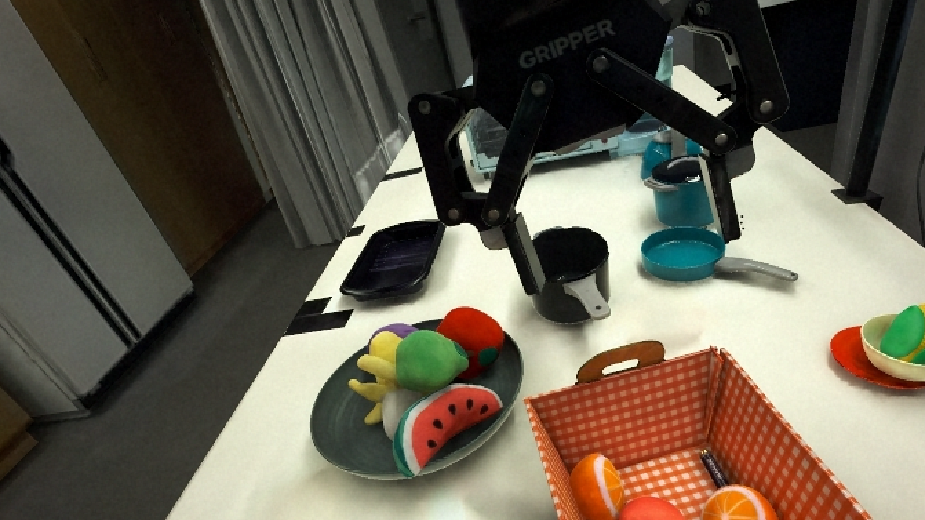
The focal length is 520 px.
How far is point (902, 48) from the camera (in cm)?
68.0
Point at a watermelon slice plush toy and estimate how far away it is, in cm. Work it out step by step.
Location: (470, 404)
Opposite edges: (394, 456), (483, 386)
Span in the image = sqrt((483 - 394)^2 + (456 - 386)^2) = 113 px
True span: about 12.0 cm
Depth = focal length * true span / span in the image = 520 * 12.0 / 113 = 55.2 cm
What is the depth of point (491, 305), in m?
0.771
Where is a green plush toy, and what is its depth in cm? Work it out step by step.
Location: (419, 356)
Opposite edges: (397, 348), (454, 377)
Span in the image = sqrt((454 - 397)^2 + (377 - 348)^2) = 64 px
True span: about 6.7 cm
Depth = focal length * true span / span in the image = 520 * 6.7 / 64 = 54.4 cm
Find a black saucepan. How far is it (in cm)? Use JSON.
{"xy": [581, 254], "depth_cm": 73.7}
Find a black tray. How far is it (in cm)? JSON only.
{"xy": [390, 266], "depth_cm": 93.9}
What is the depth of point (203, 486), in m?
0.590
